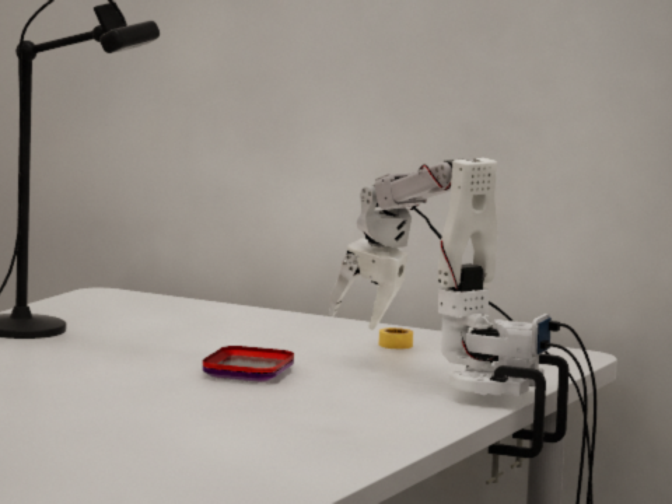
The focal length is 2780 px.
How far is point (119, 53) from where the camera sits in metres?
3.671

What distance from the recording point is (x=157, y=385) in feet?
10.169

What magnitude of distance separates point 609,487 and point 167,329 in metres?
0.583

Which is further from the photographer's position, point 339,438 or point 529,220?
point 529,220

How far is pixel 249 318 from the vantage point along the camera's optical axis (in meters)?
3.500

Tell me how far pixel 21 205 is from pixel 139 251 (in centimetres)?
38.5

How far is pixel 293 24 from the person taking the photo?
355.3 centimetres

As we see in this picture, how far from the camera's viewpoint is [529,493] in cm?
335.2

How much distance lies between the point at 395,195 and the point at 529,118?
329 mm

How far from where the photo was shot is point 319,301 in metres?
3.591

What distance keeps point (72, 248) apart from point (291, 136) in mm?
373

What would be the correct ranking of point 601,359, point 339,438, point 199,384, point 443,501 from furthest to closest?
point 443,501
point 601,359
point 199,384
point 339,438

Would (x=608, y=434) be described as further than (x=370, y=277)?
Yes

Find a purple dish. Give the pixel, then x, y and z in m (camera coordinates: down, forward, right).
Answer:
(226, 373), at (0.137, 3.136, -0.124)

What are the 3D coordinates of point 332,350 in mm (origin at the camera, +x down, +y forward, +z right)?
(118, 3325, -4)

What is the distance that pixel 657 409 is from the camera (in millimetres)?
3407

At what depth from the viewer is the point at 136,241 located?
3.699 m

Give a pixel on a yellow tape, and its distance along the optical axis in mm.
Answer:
[405, 339], 3346 mm

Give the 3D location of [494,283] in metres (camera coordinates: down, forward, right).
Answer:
(0.039, 3.479, 0.199)
